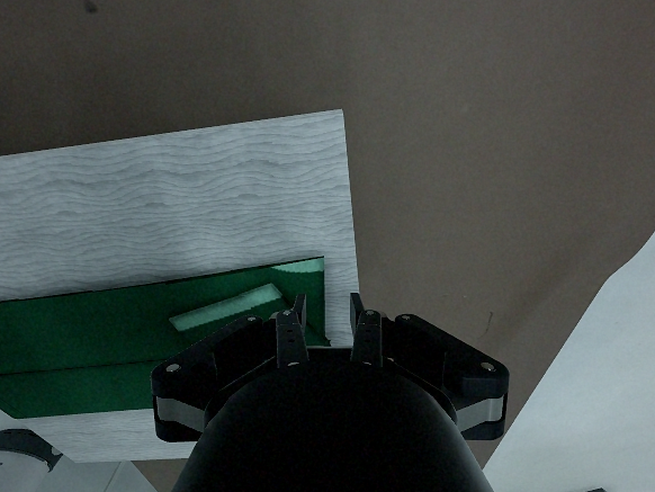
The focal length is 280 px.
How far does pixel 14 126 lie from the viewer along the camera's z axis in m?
0.248

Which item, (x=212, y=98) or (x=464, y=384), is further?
(x=212, y=98)

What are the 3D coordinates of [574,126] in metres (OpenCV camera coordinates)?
(0.218, -0.106, 0.245)

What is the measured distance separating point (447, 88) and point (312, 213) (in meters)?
0.159

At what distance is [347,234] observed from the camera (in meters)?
0.201

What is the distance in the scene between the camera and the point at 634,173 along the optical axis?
10.49 inches

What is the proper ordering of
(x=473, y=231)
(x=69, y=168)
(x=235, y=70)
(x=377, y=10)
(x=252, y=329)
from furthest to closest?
(x=473, y=231)
(x=235, y=70)
(x=377, y=10)
(x=69, y=168)
(x=252, y=329)

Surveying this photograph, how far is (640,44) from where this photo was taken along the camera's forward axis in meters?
0.212

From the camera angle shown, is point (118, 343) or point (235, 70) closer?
point (235, 70)

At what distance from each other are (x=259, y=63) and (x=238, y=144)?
101 millimetres

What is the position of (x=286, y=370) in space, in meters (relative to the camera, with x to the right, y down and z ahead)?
(-0.010, 0.030, 0.068)

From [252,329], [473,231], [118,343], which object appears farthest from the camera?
[473,231]

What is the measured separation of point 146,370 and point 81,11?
1.004ft

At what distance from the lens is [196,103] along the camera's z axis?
0.776ft

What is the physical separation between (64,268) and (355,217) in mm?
252

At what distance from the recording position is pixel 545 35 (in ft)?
0.686

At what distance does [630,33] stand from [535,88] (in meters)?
0.068

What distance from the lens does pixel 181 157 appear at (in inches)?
6.75

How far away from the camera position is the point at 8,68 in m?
0.223

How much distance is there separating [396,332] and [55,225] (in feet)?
0.798

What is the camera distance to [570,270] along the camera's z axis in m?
0.329

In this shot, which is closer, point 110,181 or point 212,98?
point 110,181

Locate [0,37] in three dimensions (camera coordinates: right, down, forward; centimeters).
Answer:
(-25.5, -16.3, 21.2)
